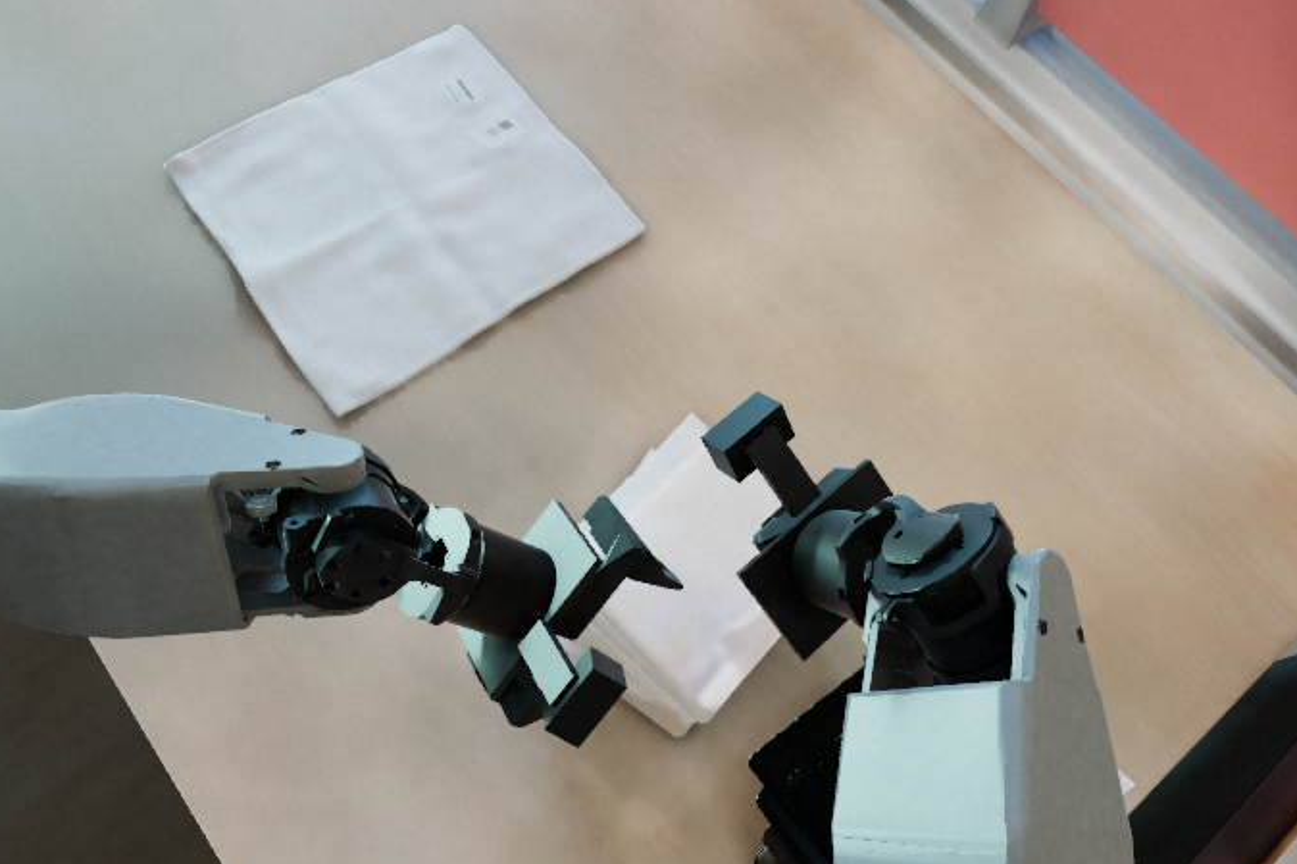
[request] Tell me the width of the white towel located at (426, 245) in the real world. I need it in meters. Roughly is fine.
[reply] Roughly 0.31 m.
[request] How far from the camera would you say the white towel located at (426, 245) is (meters)? Roughly is fine.
[reply] Roughly 0.80 m.
